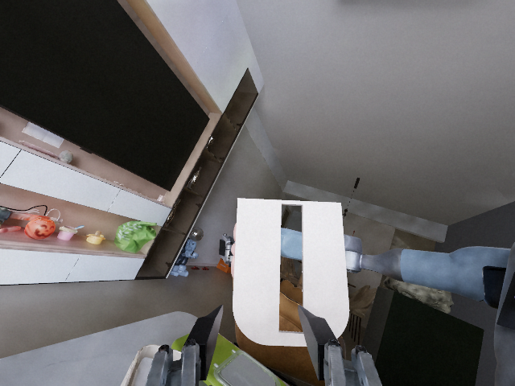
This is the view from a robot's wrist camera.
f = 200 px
* **the spot at pixel (x=504, y=285) offset from the gripper tips along pointing direction:** 14 cm
* **the spot at pixel (x=270, y=229) forward offset from the gripper tips along the gripper's pointing direction:** 4 cm
* **finger alignment to the spot at pixel (x=270, y=229):** Right 1 cm; up 6 cm
* **the spot at pixel (x=271, y=284) up/down from approach axis (gripper frame):** Up 1 cm
* **lateral move to align with the slotted plate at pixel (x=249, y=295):** Left 1 cm
